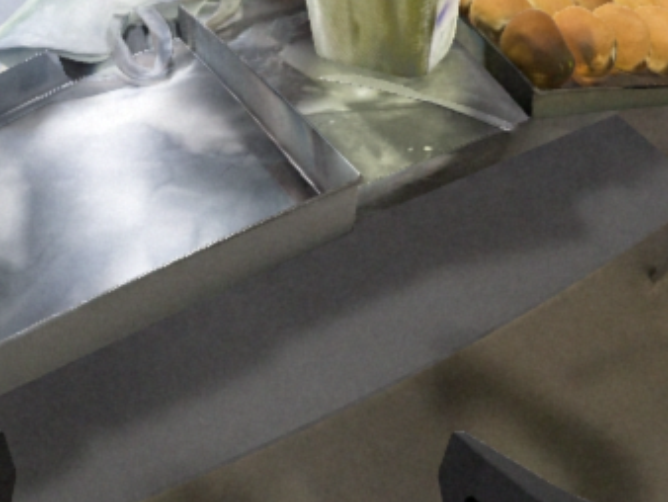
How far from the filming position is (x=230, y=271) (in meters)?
0.347

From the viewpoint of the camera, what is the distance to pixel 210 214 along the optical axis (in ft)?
1.329

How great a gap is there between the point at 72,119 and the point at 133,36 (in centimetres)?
13.9

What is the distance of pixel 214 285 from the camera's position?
349 mm

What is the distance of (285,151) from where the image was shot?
17.69 inches

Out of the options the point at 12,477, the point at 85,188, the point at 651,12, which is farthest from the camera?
the point at 651,12

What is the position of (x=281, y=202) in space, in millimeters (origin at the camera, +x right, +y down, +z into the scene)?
(-40, -38, 411)

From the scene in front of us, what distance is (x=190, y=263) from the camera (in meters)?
0.319

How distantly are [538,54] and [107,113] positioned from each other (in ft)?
1.448

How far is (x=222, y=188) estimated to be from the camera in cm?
42.3

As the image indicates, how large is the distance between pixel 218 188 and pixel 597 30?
429mm

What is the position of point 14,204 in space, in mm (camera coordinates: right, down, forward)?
(-293, -50, 427)

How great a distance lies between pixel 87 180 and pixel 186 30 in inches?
9.58

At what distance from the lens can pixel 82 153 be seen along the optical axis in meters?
0.467

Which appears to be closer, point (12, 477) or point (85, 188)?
point (12, 477)

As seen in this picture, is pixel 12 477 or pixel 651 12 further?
pixel 651 12

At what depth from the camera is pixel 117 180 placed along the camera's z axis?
17.19 inches

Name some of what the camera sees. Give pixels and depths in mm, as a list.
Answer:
- dark baking tray [661,87]: 482 mm
- rectangular steel pan [44,159]: 466 mm
